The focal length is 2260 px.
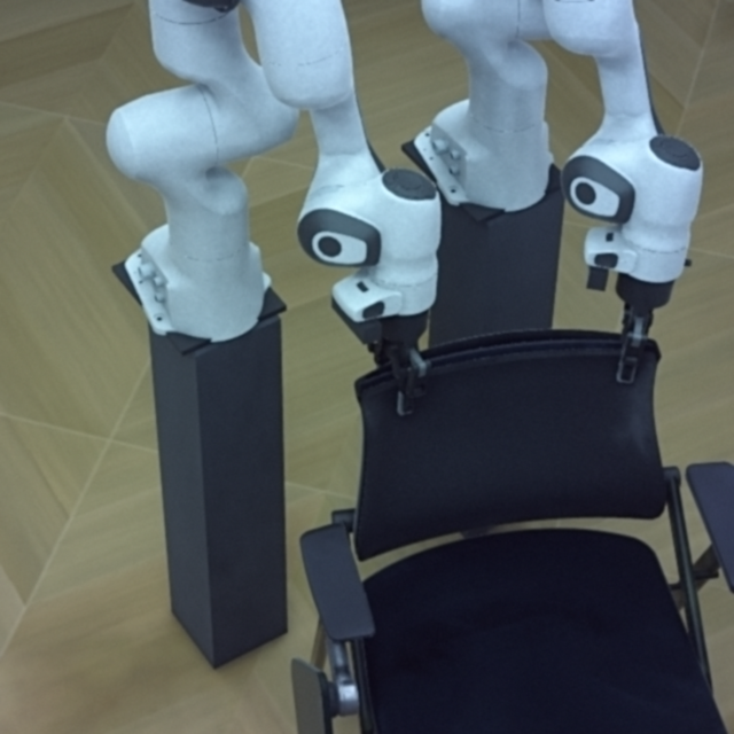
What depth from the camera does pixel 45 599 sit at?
12.365 ft

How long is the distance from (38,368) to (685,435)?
1.178 metres

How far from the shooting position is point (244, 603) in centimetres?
360.0

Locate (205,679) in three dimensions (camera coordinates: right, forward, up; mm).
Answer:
(-260, 3660, -505)

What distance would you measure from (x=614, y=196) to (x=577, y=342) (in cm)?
24.6

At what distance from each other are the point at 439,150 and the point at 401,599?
0.677m

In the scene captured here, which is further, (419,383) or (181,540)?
(181,540)

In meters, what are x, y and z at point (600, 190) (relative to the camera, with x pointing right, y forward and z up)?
(0.299, 2.903, 0.226)

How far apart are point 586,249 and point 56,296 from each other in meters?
1.571

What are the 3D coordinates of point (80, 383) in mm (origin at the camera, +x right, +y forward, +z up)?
(-519, 4111, -30)

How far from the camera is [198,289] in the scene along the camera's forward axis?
3.107 meters

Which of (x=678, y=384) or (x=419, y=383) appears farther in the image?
(x=678, y=384)

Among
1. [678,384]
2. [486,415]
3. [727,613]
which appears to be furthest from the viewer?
[678,384]

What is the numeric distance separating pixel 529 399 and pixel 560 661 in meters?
0.362

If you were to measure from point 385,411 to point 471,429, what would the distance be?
13.4 centimetres

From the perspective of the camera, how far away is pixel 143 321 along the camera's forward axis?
166.24 inches

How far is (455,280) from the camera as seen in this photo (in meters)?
3.504

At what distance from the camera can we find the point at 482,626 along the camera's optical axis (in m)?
3.143

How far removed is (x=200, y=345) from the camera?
3.150 meters

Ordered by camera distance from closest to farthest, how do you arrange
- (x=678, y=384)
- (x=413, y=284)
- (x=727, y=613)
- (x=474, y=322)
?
(x=413, y=284)
(x=474, y=322)
(x=727, y=613)
(x=678, y=384)

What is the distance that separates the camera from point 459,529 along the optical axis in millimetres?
3179

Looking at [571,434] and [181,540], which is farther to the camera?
[181,540]

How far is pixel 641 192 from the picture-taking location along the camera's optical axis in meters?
2.890
